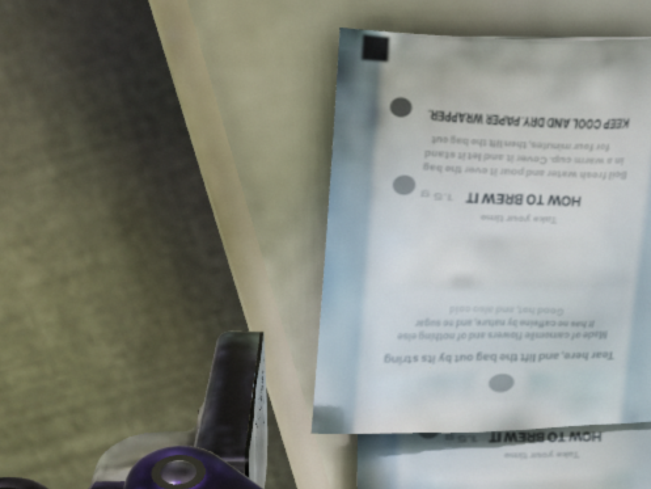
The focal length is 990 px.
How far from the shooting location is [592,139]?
0.176 metres

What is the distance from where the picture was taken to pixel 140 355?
68.0 centimetres

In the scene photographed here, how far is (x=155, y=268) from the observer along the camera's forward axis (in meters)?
0.659

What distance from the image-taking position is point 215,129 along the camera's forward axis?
179 mm

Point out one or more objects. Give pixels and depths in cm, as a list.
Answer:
- tea sachet (554, 197): 17.9 cm

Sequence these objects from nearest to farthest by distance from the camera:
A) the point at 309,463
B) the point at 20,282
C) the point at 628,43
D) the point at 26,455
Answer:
the point at 628,43 → the point at 309,463 → the point at 20,282 → the point at 26,455

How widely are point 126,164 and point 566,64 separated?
0.496 meters

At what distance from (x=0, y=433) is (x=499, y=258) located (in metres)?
0.593

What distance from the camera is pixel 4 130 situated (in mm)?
629

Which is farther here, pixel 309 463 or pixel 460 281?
pixel 309 463

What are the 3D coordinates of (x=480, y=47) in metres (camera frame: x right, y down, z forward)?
(0.027, -0.034, 0.170)

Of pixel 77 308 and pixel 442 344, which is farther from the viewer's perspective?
pixel 77 308

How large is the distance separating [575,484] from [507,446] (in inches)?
0.63

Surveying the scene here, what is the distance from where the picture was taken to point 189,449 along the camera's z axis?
0.116m

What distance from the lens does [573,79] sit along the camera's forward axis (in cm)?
17.2

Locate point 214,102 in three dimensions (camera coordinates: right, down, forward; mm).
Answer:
(-20, -26, 178)

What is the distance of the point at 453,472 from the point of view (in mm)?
196
